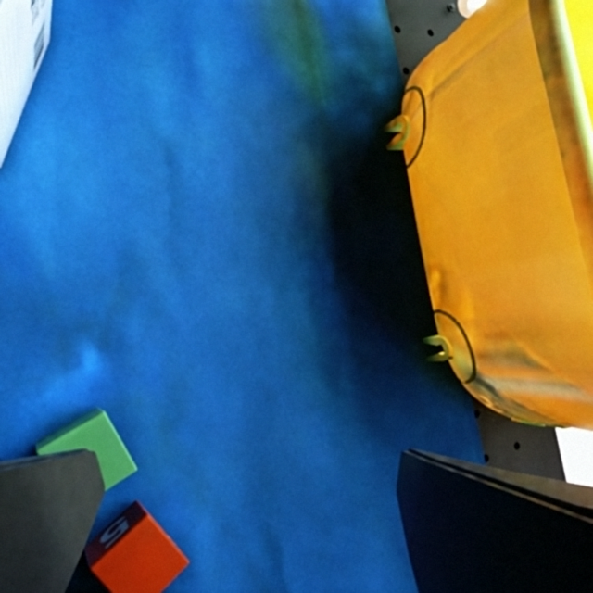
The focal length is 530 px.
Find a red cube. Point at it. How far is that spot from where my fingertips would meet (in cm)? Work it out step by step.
Where the fingertips would meet: at (250, 468), depth ≈ 10.6 cm
Red cube: at (122, 568), depth ≈ 22.1 cm
Ahead = object depth - fingertip depth = 22.1 - 10.6 = 11.5 cm
Right of the fingertips ≈ -6.3 cm
Down from the fingertips ≈ 7.9 cm
Straight-line distance = √(ahead² + right² + down²) = √(11.5² + (-6.3)² + 7.9²) = 15.3 cm
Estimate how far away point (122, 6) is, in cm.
28.4
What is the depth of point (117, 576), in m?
0.22
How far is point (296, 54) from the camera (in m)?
0.33
